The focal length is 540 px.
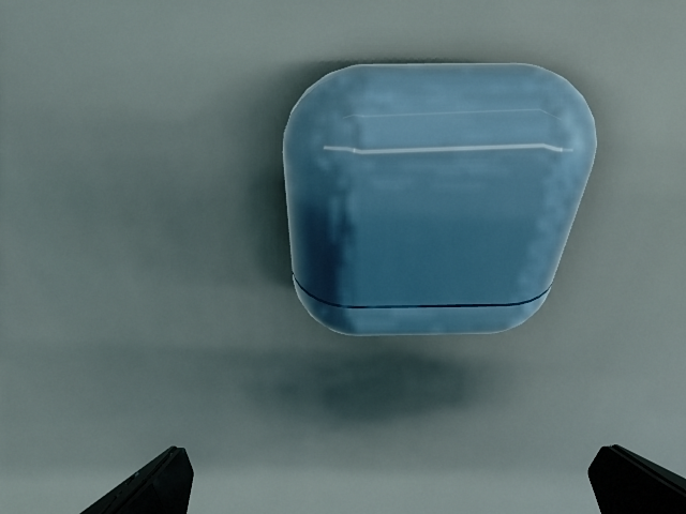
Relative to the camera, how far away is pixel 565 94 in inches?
2.76

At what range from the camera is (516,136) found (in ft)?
0.225

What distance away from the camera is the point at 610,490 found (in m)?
0.109

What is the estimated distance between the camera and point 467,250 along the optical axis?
7.8 cm

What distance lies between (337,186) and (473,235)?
2.1 centimetres

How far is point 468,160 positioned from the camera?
0.228 ft

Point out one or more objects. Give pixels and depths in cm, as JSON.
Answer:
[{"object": "blue earbud case", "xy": [373, 176], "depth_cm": 7.0}]

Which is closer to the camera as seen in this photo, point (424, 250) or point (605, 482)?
point (424, 250)

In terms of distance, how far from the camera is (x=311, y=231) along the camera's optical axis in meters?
0.079

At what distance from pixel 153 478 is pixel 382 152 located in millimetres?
70

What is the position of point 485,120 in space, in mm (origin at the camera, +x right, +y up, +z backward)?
(18, 17, -68)

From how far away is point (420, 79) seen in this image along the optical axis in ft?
0.231

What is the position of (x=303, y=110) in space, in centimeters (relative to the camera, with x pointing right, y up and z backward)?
(-0.5, 2.0, -7.2)

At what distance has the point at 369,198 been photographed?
7.2 centimetres

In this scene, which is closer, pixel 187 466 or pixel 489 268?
pixel 489 268
